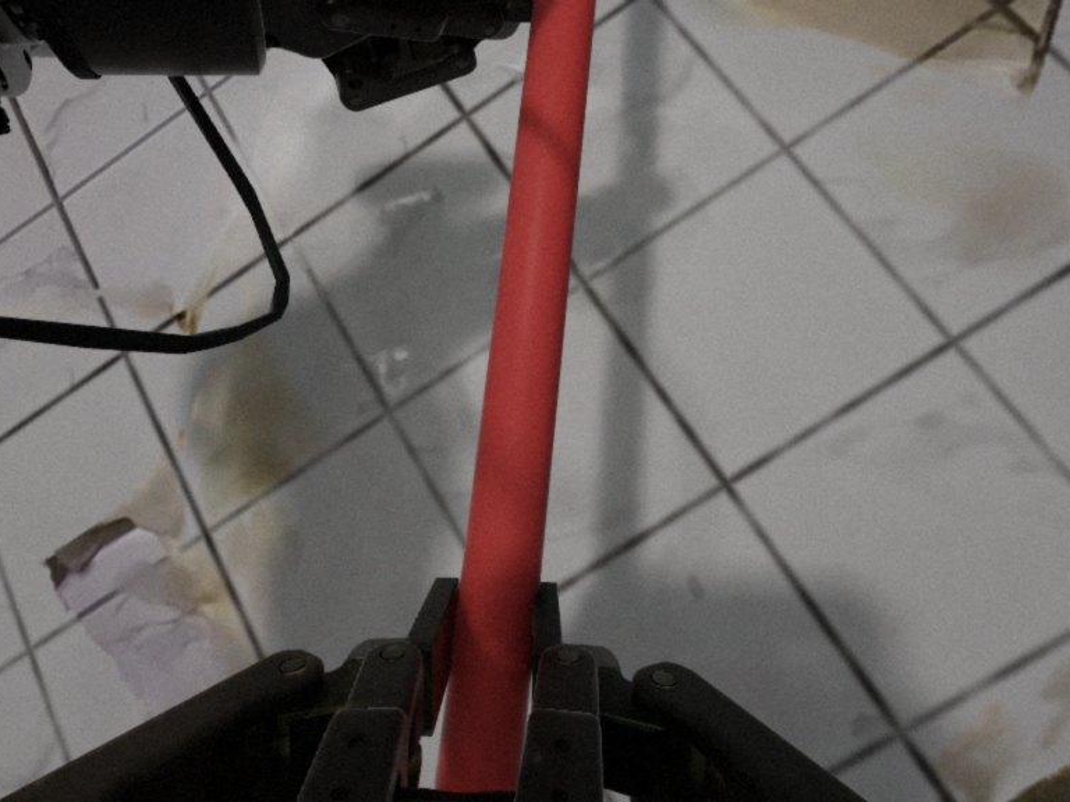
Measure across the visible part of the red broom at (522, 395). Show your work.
True span ≈ 2.2 cm
Endpoints: (483, 391), (557, 400)
Span in the image = √((557 - 483)² + (400 - 391)²) = 75 px
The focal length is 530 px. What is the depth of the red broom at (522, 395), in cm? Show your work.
Distance = focal length × true span / span in the image = 530 × 2.2 / 75 = 15.5 cm
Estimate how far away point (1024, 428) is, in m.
0.28
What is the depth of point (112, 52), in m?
0.14
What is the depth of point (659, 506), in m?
0.31
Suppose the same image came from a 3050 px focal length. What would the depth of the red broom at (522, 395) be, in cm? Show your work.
Distance = focal length × true span / span in the image = 3050 × 2.2 / 75 = 89.5 cm
